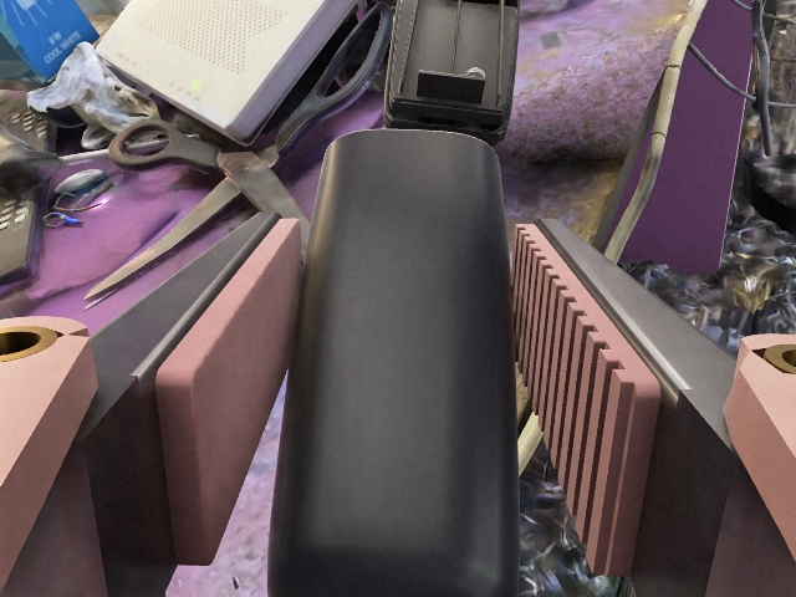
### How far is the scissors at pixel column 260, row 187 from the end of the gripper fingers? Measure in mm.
268

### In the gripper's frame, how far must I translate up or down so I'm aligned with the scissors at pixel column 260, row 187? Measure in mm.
down by 30

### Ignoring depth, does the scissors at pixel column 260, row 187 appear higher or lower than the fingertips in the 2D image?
higher

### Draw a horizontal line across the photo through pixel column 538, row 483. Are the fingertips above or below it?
above

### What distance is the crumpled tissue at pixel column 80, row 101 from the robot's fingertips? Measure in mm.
410

